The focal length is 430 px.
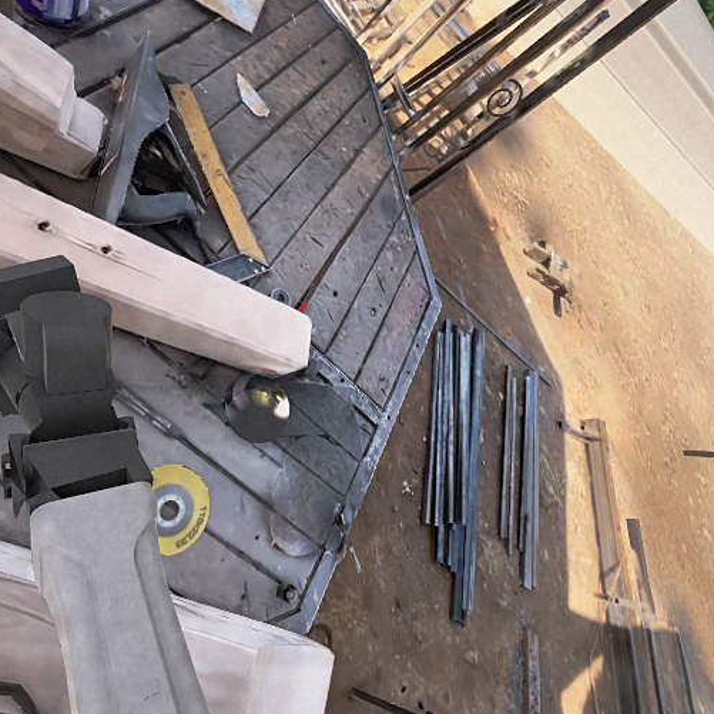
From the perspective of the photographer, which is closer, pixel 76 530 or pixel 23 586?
pixel 76 530

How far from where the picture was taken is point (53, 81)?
1.220ft

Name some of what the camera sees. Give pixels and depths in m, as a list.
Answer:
- yellow square ruler (213, 167): 0.620 m

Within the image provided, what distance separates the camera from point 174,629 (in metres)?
0.190

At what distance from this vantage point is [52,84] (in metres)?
0.371

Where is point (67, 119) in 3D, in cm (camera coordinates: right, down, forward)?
(-33.3, -27.1, 42.9)

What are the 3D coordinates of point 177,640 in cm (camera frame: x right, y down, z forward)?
(-8.4, 12.8, 18.7)

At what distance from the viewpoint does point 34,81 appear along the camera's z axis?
35.7 centimetres

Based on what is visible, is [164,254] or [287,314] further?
[287,314]

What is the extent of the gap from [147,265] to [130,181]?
0.502 ft

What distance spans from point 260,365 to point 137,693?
0.424 m

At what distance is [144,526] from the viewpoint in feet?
0.726

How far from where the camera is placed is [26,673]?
0.877 ft

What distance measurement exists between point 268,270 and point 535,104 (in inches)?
49.13

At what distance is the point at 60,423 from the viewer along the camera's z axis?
260 millimetres

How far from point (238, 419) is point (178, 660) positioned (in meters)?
0.406

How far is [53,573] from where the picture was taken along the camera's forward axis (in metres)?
0.190

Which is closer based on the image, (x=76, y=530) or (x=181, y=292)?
(x=76, y=530)
